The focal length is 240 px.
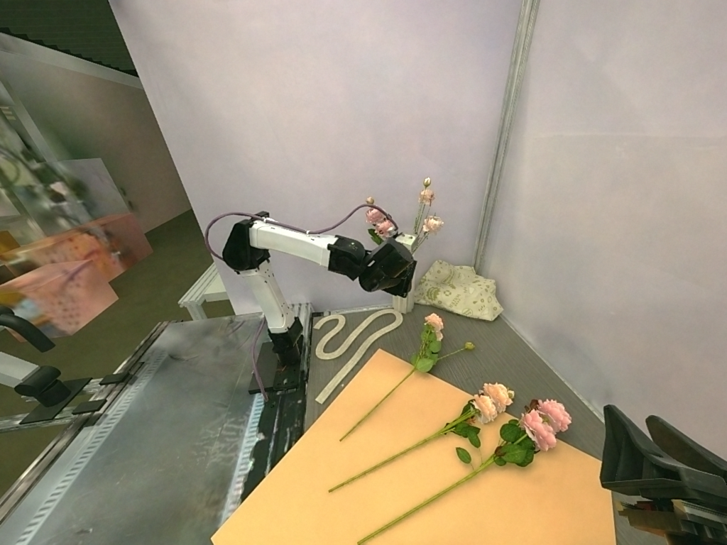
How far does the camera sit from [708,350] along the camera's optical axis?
41.0 centimetres

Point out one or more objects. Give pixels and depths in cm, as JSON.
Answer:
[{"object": "pale pink flower", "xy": [426, 194], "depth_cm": 75.3}, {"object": "peach flower", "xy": [492, 396], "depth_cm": 59.2}, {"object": "cream wavy strip", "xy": [339, 378], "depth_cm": 70.2}, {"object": "cream patterned cloth", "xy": [441, 291], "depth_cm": 93.0}]

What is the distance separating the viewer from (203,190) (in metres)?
0.768

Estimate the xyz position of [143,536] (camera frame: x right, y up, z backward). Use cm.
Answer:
(-40.0, -47.9, -43.9)

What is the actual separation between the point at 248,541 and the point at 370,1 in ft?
3.924

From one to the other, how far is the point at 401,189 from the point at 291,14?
21.09 inches

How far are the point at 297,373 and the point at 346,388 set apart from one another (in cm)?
15.0

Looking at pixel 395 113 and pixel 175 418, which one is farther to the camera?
pixel 395 113

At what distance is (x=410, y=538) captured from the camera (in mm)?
419

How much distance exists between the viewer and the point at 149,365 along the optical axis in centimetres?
78.5

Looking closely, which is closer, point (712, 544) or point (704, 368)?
point (712, 544)

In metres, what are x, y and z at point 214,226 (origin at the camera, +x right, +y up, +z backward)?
(-0.510, 0.159, -0.825)

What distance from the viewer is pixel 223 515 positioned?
0.457 m

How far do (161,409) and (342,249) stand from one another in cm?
67.0

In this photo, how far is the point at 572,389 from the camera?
2.185 ft

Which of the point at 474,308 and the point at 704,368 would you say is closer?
the point at 704,368

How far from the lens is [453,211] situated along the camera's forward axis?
923mm

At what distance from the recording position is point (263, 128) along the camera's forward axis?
2.337 feet
